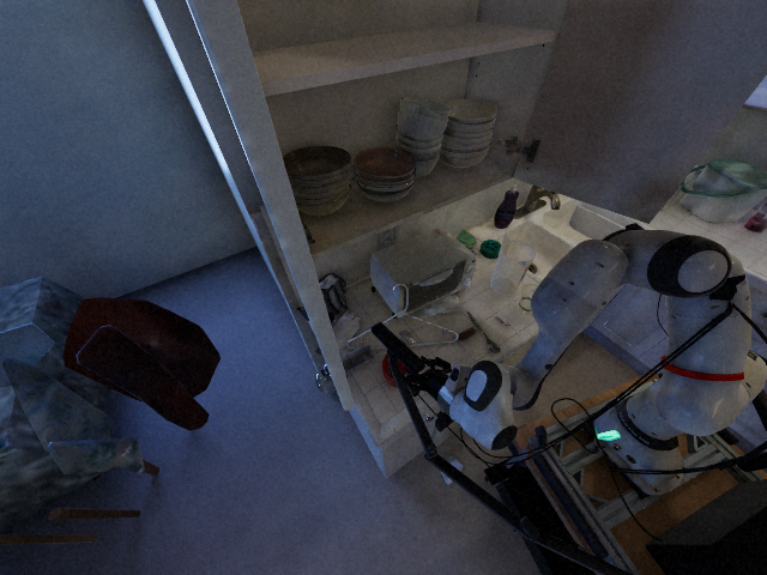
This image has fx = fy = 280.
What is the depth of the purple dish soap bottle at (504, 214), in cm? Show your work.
Actual size ~ 20.1 cm
Endpoints: (500, 228), (512, 192)
Size in the image = sqrt((512 - 500)**2 + (228 - 192)**2) = 38 px
Distance = focal length * actual size / size in the image = 280 * 20.1 / 38 = 148.1 cm
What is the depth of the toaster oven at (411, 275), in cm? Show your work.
Actual size ~ 44.8 cm
Endpoints: (371, 291), (472, 252)
Size in the image = sqrt((472 - 371)**2 + (291 - 252)**2) = 108 px
Distance = focal length * actual size / size in the image = 280 * 44.8 / 108 = 116.1 cm
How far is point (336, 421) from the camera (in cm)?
177.1
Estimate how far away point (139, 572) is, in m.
1.346
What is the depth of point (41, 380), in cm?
119.0
